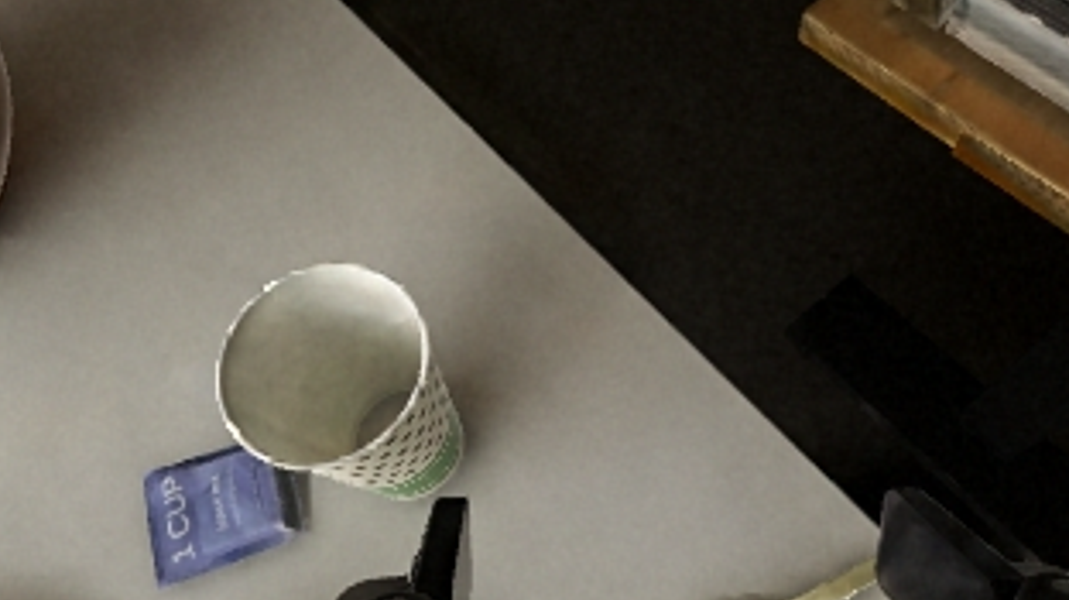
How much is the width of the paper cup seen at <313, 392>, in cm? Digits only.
9.8
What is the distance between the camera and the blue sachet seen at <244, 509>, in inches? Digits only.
15.6
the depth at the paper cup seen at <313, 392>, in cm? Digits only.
36.7
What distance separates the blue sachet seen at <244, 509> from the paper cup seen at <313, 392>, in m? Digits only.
0.081
